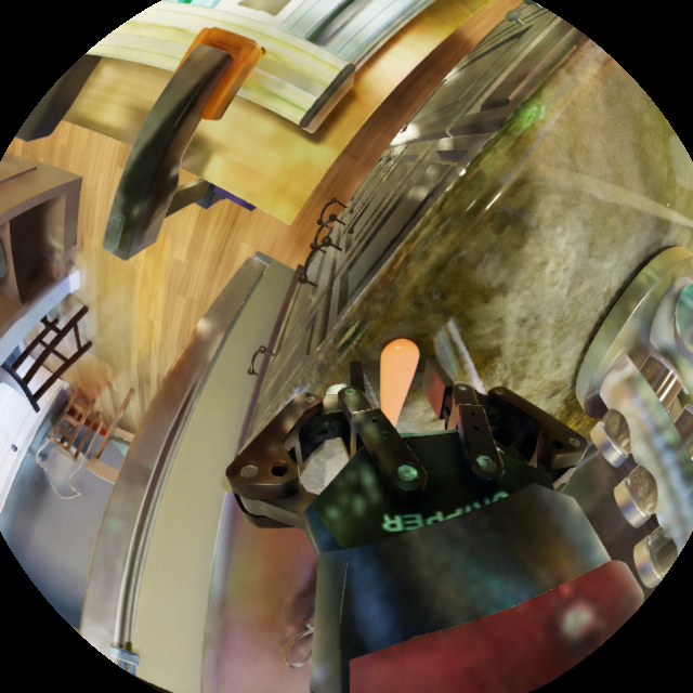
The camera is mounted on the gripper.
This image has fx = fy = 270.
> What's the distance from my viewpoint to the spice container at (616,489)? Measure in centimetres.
11.2 cm.
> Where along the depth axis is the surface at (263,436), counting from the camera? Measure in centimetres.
9.1 cm.
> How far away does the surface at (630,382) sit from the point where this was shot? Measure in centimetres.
11.9 cm.
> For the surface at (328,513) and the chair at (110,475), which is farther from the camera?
The chair at (110,475).
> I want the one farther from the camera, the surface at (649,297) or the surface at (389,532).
The surface at (649,297).
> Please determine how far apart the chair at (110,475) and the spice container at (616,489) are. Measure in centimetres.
206.3 cm.
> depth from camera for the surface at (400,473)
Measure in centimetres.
7.0 cm.
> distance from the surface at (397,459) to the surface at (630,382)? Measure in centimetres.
20.0 cm.
